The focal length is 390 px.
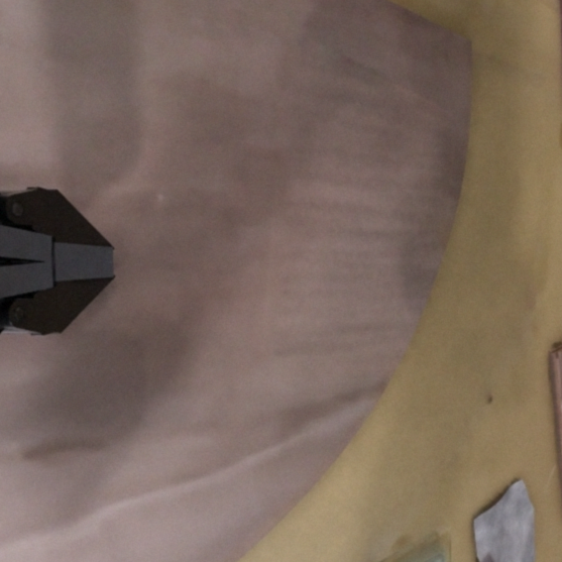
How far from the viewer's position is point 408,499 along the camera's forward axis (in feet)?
0.95

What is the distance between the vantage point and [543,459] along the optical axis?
0.37 metres

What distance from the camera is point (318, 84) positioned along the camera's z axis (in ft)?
0.76

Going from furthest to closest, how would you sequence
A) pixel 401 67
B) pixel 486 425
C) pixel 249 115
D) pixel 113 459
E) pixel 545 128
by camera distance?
pixel 545 128 > pixel 486 425 > pixel 401 67 > pixel 249 115 > pixel 113 459

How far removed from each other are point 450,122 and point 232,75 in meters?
0.17

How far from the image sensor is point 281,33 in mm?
218

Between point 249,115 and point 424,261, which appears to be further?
point 424,261

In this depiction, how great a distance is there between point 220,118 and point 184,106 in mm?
19

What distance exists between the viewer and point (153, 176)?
0.19 metres

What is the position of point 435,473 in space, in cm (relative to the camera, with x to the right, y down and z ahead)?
(11.8, 14.6, 30.1)

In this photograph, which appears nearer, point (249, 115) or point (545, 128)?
point (249, 115)

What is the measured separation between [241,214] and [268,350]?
0.08 metres

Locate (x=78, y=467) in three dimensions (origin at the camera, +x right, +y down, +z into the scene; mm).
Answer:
(-92, 85, 180)

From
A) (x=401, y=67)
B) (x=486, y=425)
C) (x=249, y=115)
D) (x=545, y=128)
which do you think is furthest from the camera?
(x=545, y=128)

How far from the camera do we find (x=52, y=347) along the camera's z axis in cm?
17.3

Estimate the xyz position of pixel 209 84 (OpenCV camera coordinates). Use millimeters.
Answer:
(-37, -101, 200)

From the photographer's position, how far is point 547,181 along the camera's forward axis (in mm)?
356

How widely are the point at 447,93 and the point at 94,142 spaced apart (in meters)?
0.24

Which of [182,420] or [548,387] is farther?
[548,387]

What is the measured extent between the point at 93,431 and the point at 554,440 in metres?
0.41

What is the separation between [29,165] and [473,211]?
11.64 inches

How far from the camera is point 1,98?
160 millimetres

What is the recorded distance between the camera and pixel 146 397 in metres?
0.19
